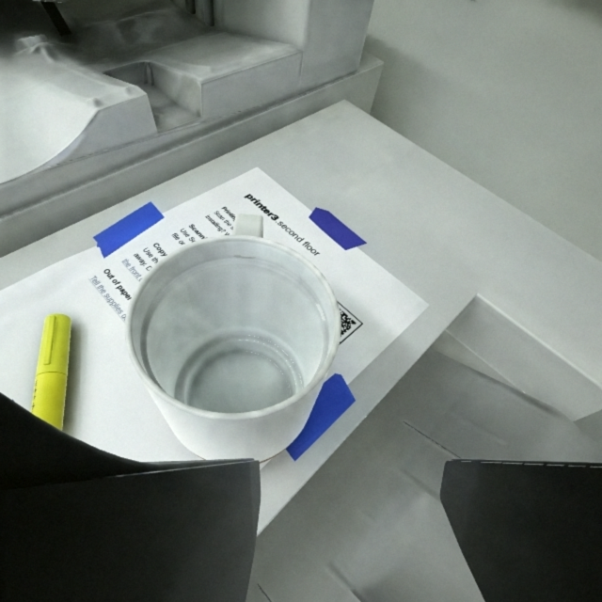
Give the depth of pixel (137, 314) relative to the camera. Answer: Around 16.0 cm.
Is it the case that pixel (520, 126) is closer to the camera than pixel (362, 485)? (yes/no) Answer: No.
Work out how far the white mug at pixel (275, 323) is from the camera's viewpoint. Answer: Around 23.3 cm.
